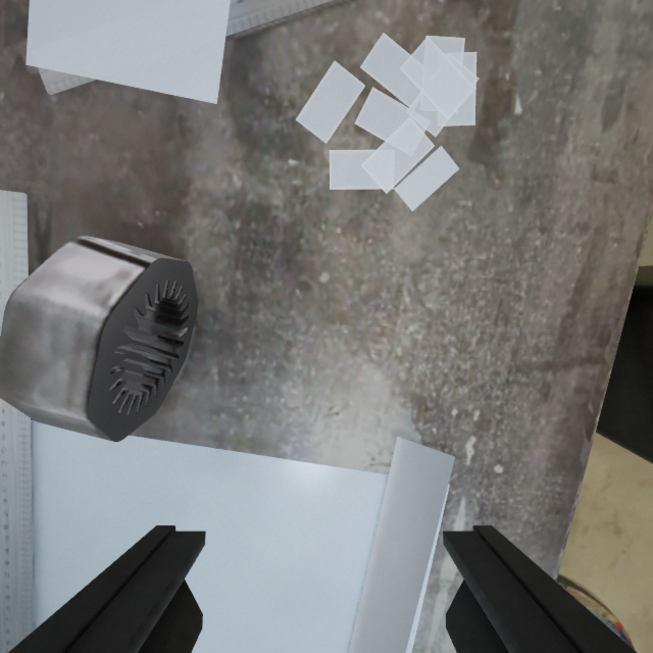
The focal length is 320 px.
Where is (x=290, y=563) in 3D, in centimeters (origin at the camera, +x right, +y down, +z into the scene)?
(-2.8, 18.3, 24.8)

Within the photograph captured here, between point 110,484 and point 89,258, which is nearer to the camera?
point 89,258

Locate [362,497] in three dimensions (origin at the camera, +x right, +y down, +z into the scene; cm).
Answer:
(2.7, 12.8, 24.0)

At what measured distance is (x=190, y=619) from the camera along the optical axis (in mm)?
70

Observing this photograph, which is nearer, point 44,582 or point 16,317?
point 16,317

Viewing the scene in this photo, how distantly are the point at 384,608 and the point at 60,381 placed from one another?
0.910 ft

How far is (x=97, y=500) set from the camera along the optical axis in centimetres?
23.8

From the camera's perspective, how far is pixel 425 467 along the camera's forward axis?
0.769 feet

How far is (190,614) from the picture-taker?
7.0 cm

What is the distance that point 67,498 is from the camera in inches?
9.36

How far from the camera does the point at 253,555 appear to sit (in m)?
0.246

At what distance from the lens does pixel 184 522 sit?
0.242 meters

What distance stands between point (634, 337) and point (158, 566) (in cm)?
31.6

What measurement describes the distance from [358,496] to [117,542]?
186mm

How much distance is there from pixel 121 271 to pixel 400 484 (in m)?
0.222

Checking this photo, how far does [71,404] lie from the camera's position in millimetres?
130

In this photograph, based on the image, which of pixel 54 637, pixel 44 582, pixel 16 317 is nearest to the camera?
pixel 54 637
